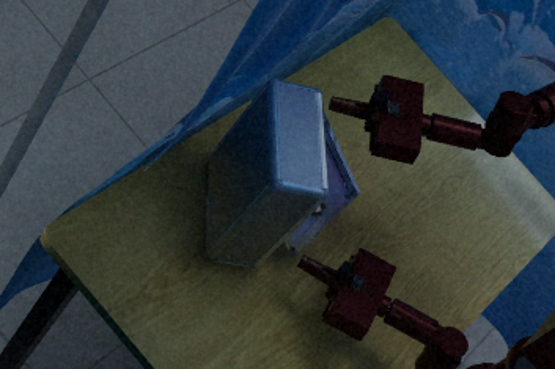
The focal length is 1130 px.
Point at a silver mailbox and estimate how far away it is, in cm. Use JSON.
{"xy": [264, 203], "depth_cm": 179.8}
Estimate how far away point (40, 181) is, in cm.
270.8
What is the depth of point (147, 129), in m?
2.941
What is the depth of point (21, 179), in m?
2.686
